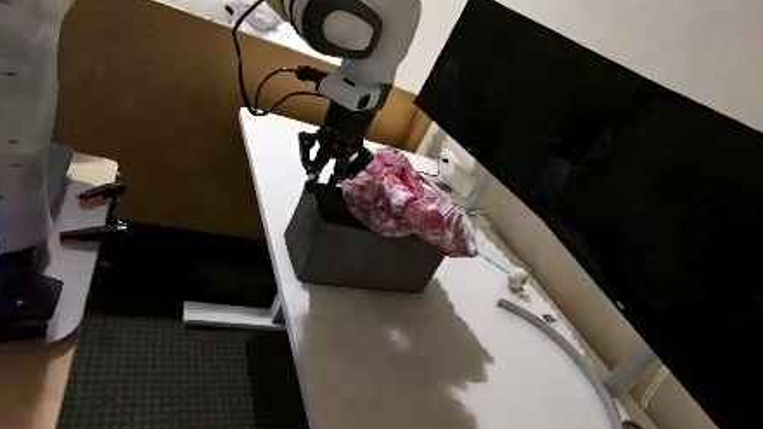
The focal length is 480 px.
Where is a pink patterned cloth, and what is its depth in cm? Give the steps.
Location: (390, 211)
Endpoints: (389, 236), (437, 190)
Size in pixels = √((437 − 389)² + (236 − 190)²) = 66 px
True size ≈ 12.5 cm
Distance = focal length × true size / size in pixels = 480 × 12.5 / 66 = 90.9 cm
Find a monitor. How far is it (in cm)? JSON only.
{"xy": [750, 263], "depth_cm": 70.5}
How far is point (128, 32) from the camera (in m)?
1.312
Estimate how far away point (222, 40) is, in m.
1.402
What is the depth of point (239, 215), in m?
1.765
